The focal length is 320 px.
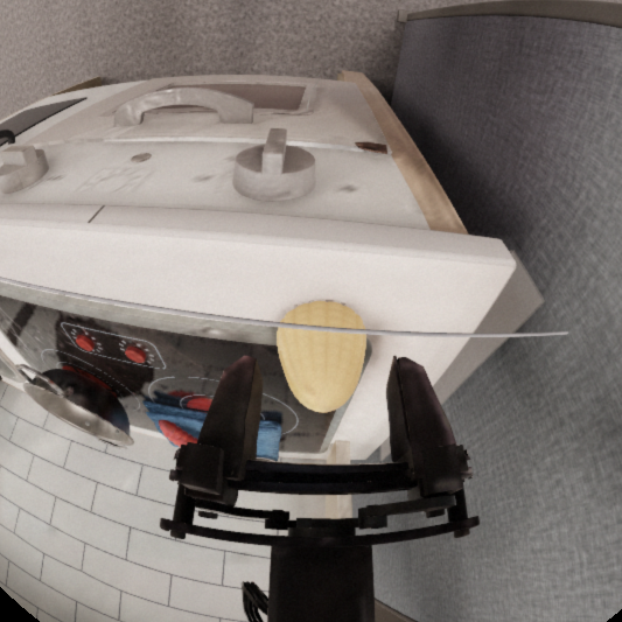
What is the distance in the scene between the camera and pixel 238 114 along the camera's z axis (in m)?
0.195

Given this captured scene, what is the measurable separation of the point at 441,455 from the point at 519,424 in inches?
6.19

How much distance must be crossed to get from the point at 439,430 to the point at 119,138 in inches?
10.20

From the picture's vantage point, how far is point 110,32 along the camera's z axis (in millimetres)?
419

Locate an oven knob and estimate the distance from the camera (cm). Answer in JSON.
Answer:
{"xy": [295, 179], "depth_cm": 13.0}

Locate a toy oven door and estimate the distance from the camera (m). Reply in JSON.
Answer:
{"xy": [347, 124], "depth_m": 0.217}

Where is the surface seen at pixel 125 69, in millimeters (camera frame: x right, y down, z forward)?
(-456, -544, 500)

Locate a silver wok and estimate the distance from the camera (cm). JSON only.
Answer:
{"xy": [83, 392], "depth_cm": 17.1}

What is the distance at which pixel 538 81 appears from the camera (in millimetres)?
145

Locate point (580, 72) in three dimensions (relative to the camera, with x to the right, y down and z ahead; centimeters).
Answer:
(17.1, -13.9, 10.4)

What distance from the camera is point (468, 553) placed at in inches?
8.32

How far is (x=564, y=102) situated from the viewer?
0.417ft

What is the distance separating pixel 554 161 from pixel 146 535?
1.545ft

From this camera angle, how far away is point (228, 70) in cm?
52.7

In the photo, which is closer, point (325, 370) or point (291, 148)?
point (325, 370)

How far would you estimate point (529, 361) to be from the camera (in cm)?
18.8

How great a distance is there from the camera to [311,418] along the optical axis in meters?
0.209

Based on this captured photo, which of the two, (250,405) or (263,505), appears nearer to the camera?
(250,405)

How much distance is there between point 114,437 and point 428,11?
0.678 meters

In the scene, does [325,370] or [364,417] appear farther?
[364,417]
